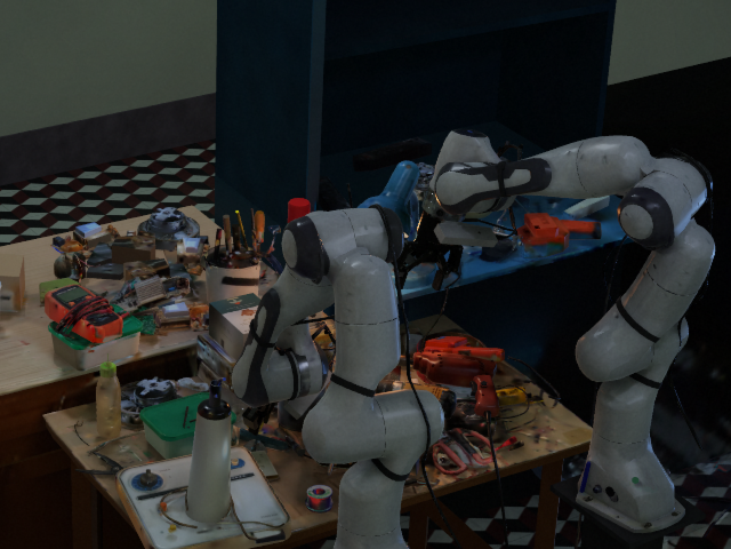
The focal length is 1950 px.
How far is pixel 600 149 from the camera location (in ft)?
11.558

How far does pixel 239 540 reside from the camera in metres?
3.614

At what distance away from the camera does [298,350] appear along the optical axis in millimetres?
3666

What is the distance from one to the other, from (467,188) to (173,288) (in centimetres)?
86.8

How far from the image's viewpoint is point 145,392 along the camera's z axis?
158.22 inches

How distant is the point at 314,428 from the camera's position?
10.909 feet

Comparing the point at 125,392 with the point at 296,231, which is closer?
the point at 296,231

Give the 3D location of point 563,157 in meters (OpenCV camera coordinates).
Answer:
(0.363, -0.214, 3.569)

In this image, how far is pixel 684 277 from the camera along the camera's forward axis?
138.28 inches

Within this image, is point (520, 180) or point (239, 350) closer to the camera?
point (520, 180)

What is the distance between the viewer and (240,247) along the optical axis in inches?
167.93

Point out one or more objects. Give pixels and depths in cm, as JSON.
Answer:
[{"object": "orange digital multimeter", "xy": [109, 324], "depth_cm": 400.3}]

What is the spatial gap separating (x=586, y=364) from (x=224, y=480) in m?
0.706

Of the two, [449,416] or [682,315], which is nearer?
[682,315]

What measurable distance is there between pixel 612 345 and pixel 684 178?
0.346m

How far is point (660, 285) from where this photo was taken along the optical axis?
11.607 ft

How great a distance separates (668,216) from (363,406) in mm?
639

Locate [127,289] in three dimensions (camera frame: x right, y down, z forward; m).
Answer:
(-0.519, 0.034, 4.262)
